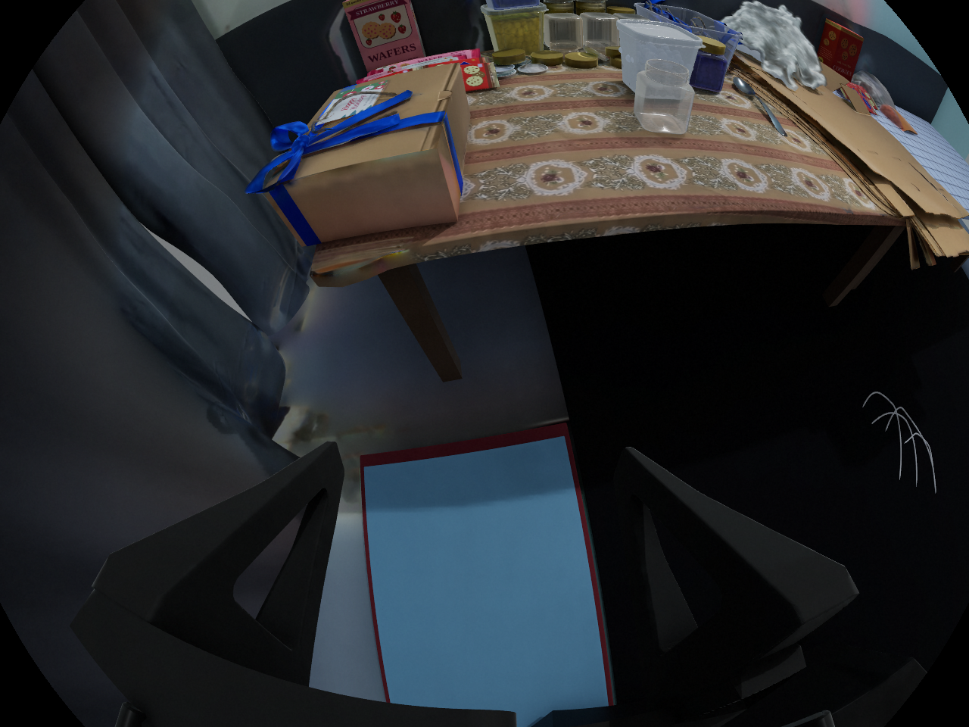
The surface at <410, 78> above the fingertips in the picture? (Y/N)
Y
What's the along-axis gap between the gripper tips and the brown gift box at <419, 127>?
257 mm
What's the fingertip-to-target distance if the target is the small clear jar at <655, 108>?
438 mm
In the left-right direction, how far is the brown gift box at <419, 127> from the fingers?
left 54 mm
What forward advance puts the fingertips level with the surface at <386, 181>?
239 mm
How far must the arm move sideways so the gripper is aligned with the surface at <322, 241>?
left 165 mm
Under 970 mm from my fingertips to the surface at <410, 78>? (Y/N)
Y
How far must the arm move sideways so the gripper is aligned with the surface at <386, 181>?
left 81 mm
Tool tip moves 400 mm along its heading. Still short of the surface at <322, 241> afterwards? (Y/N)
N
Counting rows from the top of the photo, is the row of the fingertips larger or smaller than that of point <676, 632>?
smaller
